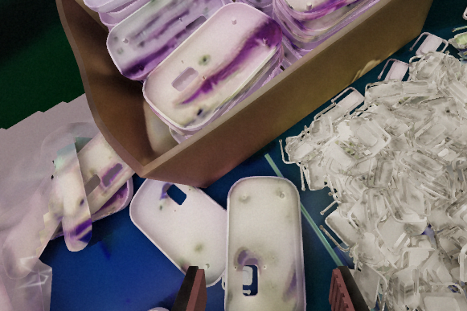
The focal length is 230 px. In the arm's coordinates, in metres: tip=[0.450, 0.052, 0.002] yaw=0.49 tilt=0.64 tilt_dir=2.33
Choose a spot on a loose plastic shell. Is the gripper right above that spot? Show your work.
Loose plastic shell: at (271, 242)
Going straight down, the gripper lands at: (276, 256)
Gap right in the image ≈ -0.003 m
Gap up in the image ≈ 0.007 m
Image right, in the arm's axes = (cos(yaw), sin(yaw)) = (cos(0.49), sin(0.49)) = (0.882, 0.471)
Image up, in the arm's axes = (-sin(yaw), cos(yaw)) = (-0.471, 0.882)
Move = gap right × image right + gap up × image up = -0.003 × (0.882, 0.471) + 0.007 × (-0.471, 0.882) = (-0.006, 0.005) m
New position = tip + move = (0.450, 0.052) + (-0.006, 0.005) = (0.444, 0.057) m
Length of the move = √((-0.006)² + 0.005²) = 0.008 m
Lined up (within 0.02 m)? 0.008 < 0.02, so yes
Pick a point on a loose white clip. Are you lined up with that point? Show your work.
Loose white clip: at (432, 40)
Going straight down, the gripper lands at: (276, 256)
Gap right in the image ≈ 0.117 m
Gap up in the image ≈ 0.145 m
Image right, in the arm's axes = (cos(yaw), sin(yaw)) = (cos(0.49), sin(0.49)) = (0.882, 0.471)
Image up, in the arm's axes = (-sin(yaw), cos(yaw)) = (-0.471, 0.882)
Move = gap right × image right + gap up × image up = 0.117 × (0.882, 0.471) + 0.145 × (-0.471, 0.882) = (0.035, 0.183) m
New position = tip + move = (0.450, 0.052) + (0.035, 0.183) = (0.485, 0.235) m
Length of the move = √(0.035² + 0.183²) = 0.186 m
Lined up (within 0.02 m)? 0.186 ≥ 0.02, so no
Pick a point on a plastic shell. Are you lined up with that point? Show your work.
Plastic shell: at (223, 67)
Going straight down, the gripper lands at: (276, 256)
Gap right in the image ≈ -0.025 m
Gap up in the image ≈ 0.111 m
Image right, in the arm's axes = (cos(yaw), sin(yaw)) = (cos(0.49), sin(0.49)) = (0.882, 0.471)
Image up, in the arm's axes = (-sin(yaw), cos(yaw)) = (-0.471, 0.882)
Move = gap right × image right + gap up × image up = -0.025 × (0.882, 0.471) + 0.111 × (-0.471, 0.882) = (-0.074, 0.086) m
New position = tip + move = (0.450, 0.052) + (-0.074, 0.086) = (0.376, 0.138) m
Length of the move = √((-0.074)² + 0.086²) = 0.113 m
Lined up (within 0.02 m)? 0.113 ≥ 0.02, so no
